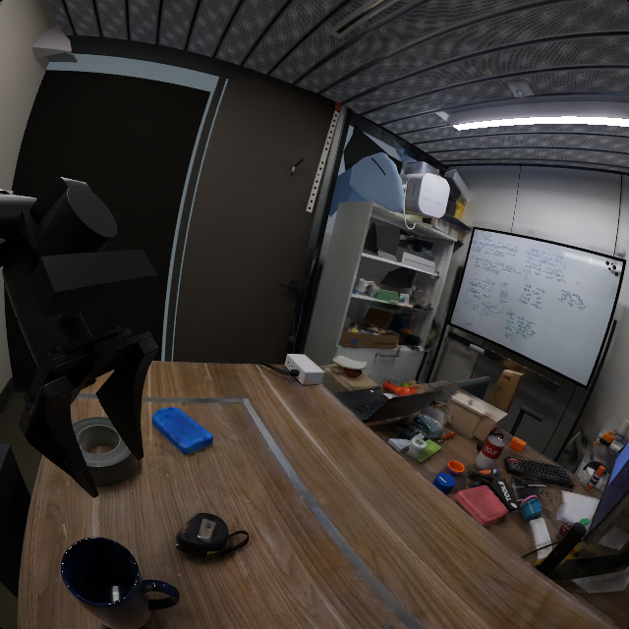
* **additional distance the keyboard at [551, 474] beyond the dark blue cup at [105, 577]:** 52 cm.
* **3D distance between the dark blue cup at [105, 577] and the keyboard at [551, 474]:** 119 cm.
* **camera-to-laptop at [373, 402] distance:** 111 cm.
